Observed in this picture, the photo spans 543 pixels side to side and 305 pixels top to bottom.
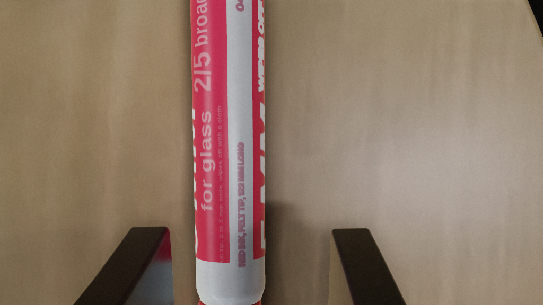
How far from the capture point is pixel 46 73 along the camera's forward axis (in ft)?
0.404

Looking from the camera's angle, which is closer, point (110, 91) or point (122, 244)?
point (122, 244)

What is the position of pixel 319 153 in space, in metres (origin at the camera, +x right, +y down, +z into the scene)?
(0.013, 0.000, 0.124)

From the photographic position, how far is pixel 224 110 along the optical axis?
0.106 m

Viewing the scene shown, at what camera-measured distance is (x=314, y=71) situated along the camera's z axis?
124 millimetres

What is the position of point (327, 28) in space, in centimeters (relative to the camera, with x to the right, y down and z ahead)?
(1.5, -3.3, 12.4)

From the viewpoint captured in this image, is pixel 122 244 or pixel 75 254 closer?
pixel 122 244

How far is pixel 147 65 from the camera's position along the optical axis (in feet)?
0.405

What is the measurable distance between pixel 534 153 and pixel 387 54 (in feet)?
0.154

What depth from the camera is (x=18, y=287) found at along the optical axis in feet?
0.403

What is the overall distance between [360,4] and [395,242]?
6.4 centimetres

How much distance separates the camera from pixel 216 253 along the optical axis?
10.6 cm

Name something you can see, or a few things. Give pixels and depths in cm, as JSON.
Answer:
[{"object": "marker", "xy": [228, 257], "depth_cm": 10.6}]

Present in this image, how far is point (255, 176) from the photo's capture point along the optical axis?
0.109 metres

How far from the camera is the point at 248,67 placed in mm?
107

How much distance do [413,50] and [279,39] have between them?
0.036 m

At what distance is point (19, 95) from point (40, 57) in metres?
0.011
